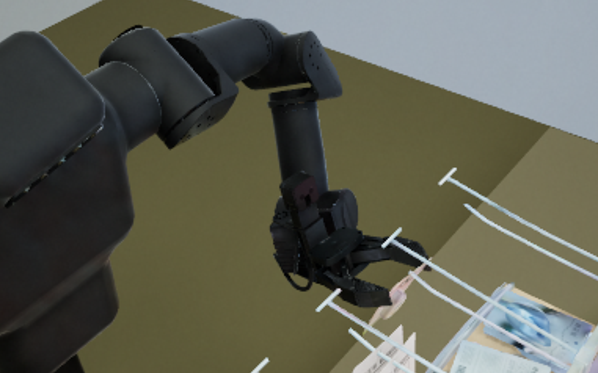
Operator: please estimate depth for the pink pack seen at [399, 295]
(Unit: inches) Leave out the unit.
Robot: 41.2
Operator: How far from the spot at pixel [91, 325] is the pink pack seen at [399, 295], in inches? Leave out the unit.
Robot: 16.0
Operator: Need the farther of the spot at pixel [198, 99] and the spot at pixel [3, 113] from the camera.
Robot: spot at pixel [198, 99]
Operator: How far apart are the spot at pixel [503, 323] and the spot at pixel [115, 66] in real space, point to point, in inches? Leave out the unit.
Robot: 31.2
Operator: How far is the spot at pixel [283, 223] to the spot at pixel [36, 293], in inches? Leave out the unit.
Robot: 16.4
